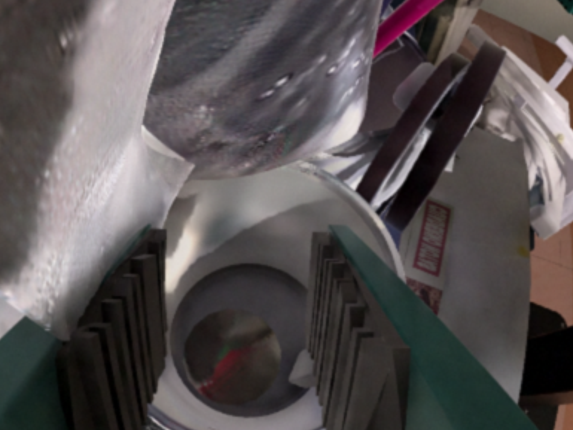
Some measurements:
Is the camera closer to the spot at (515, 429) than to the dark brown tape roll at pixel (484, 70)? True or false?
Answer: true
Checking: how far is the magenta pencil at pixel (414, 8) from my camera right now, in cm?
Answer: 10.4
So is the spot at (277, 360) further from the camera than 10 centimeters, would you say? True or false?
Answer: false
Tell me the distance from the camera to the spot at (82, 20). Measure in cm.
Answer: 2.3
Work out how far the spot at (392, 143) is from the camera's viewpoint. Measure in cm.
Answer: 12.0
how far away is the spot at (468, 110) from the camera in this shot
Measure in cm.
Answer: 11.4
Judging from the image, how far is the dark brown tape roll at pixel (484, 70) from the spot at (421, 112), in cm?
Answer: 2.9
